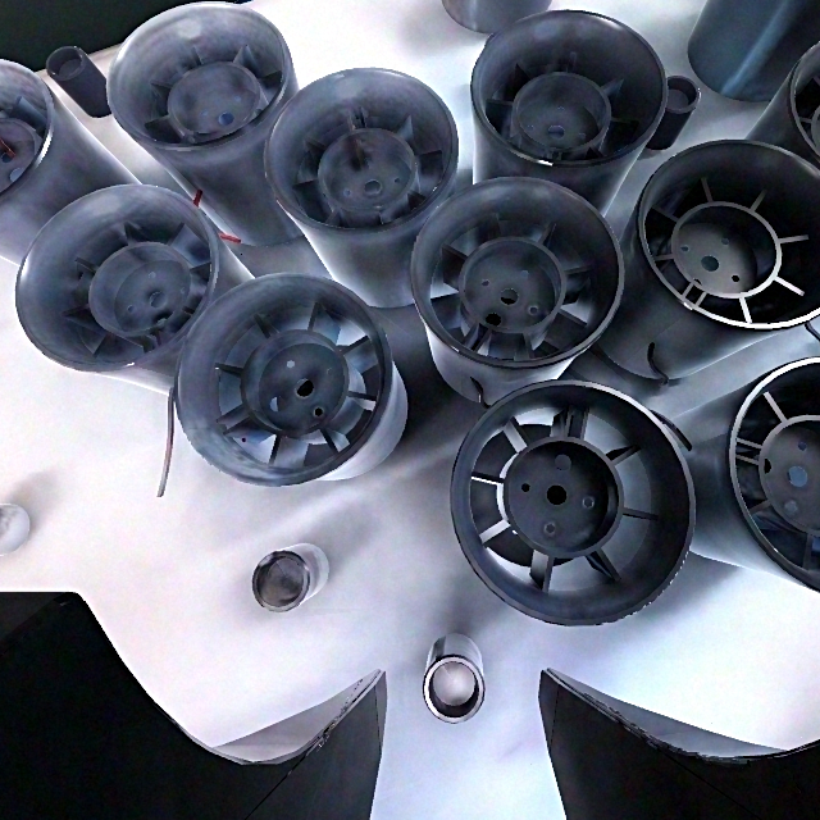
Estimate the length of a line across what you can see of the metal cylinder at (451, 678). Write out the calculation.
Real size ~ 1.7 cm
Endpoints: (424, 678), (484, 678)
Size in pixels = 484 - 424 = 60 px
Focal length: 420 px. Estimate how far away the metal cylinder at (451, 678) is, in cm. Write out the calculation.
Depth = focal length * real size / size in pixels = 420 * 1.7 / 60 = 11.9 cm
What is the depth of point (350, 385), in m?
0.116
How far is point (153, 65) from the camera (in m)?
0.137
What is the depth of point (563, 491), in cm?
13.1
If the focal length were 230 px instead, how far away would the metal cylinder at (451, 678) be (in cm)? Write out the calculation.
Depth = focal length * real size / size in pixels = 230 * 1.7 / 60 = 6.5 cm
